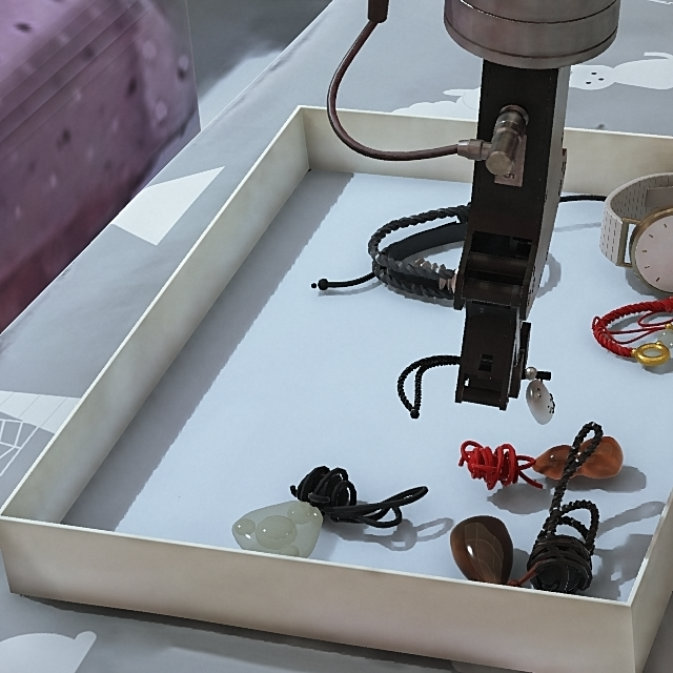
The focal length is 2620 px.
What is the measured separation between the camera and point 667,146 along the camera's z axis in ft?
3.817

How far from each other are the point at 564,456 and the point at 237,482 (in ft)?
0.420

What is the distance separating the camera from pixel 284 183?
3.950ft

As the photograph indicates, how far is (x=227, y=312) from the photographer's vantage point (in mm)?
1128

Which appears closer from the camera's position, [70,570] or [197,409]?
[70,570]

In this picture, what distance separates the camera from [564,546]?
936 millimetres

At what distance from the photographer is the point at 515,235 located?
876mm

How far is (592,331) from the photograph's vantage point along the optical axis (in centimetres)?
109.1

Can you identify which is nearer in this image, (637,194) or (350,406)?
(350,406)

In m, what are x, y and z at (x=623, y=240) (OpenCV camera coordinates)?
(0.121, -0.041, 1.103)

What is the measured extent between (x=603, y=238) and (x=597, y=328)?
0.052 metres

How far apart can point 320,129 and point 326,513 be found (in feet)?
0.930

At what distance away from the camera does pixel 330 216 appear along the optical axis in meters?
1.193

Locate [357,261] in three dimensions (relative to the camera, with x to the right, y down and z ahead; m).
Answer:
(0.009, -0.033, 1.156)

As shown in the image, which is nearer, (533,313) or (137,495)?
(137,495)

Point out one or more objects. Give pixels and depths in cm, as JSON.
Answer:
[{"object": "brown pendant", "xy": [570, 558], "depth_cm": 93.2}, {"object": "orange gourd pendant", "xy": [492, 469], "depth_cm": 98.2}, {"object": "pale green pendant", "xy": [302, 534], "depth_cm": 97.1}, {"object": "black braided bracelet", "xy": [412, 278], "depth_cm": 112.6}, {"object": "red string bracelet", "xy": [648, 357], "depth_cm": 106.0}]

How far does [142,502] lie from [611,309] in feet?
0.738

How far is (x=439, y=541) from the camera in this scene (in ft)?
3.202
